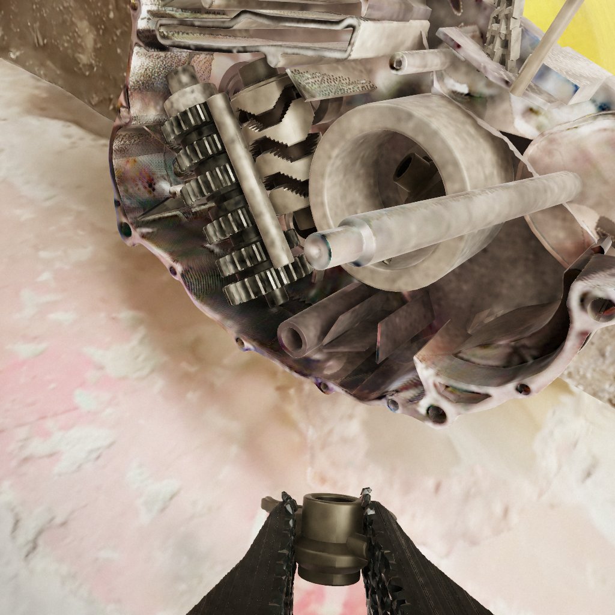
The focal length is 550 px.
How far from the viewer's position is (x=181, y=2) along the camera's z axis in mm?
266

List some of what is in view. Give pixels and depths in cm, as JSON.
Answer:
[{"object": "grey metal rod", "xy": [225, 110], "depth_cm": 26.7}]

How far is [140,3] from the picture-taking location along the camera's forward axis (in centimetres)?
25.9

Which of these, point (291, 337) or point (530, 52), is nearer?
point (530, 52)

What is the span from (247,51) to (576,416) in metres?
0.450

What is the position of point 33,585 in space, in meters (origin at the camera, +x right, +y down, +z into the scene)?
(-0.157, 0.159, 0.317)

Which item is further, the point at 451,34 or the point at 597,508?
the point at 597,508

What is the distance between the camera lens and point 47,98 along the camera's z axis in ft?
2.571

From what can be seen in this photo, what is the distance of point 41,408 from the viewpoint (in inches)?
15.81

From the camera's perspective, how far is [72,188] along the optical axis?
25.01 inches

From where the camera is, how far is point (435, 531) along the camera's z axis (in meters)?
0.392

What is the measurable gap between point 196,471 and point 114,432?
2.65 inches

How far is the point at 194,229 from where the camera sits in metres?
0.346

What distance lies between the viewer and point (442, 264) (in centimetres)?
22.4

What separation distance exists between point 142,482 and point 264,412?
10.9 centimetres

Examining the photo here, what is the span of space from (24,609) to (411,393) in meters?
0.249

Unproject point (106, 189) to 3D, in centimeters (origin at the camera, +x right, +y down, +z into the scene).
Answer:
(-23.6, -13.8, 64.8)

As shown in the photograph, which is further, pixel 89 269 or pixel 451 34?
pixel 89 269
